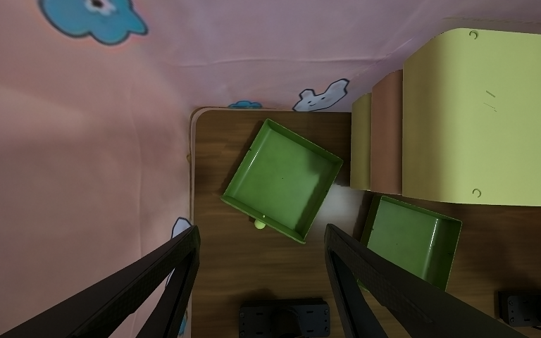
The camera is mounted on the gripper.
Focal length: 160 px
Of the two, the green drawer near (295, 164) and pixel (458, 52), the one nearest the camera is pixel (458, 52).
Of the two, pixel (448, 117) and pixel (258, 139), the one nearest the camera is pixel (448, 117).
Of the two, pixel (482, 265) and pixel (475, 143), the one nearest the camera is pixel (475, 143).
Of the two, pixel (299, 293) and pixel (461, 128), the one nearest the camera is pixel (461, 128).
distance from pixel (482, 265) to the green drawer near (295, 164) is roughly 528 mm
